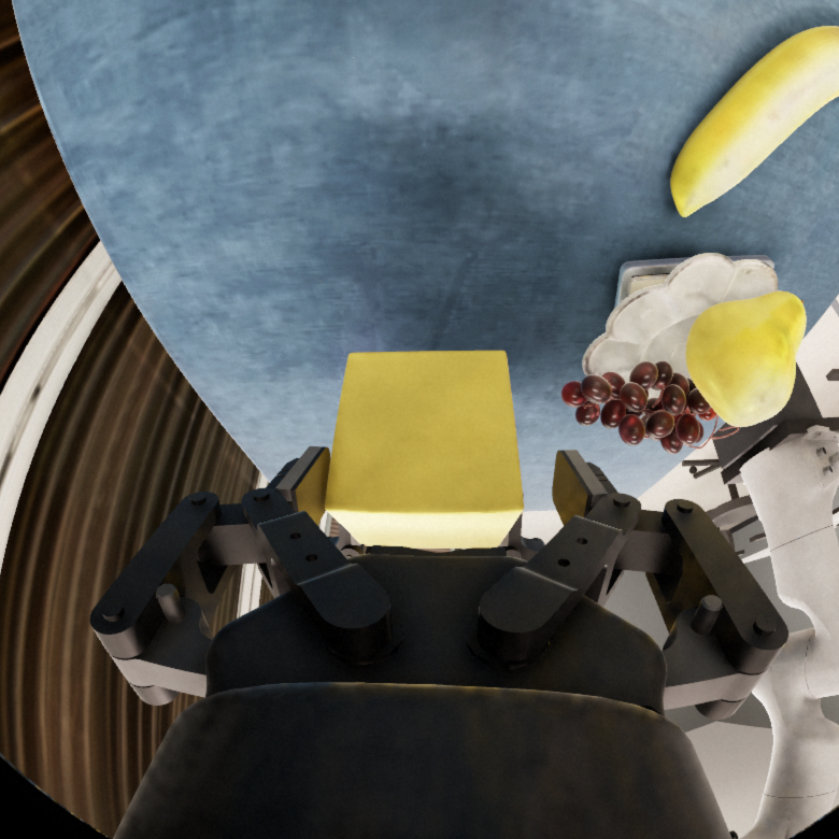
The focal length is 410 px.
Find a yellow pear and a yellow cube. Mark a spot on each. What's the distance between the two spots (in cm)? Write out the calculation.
Yellow pear: at (755, 338), depth ≈ 16.6 cm
Yellow cube: at (443, 427), depth ≈ 15.1 cm
Offset in the image plane ≈ 16.7 cm
Depth offset = 16.6 − 15.1 = 1.5 cm
Straight-line distance = √(offset in the image plane² + depth offset²) = √(16.7² + 1.5²) = 16.8 cm
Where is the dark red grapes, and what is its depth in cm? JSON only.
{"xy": [681, 421], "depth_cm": 25.4}
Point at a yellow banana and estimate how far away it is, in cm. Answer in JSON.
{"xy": [714, 146], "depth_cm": 14.0}
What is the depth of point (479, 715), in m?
0.02
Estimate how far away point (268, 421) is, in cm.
39.9
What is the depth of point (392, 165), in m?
0.19
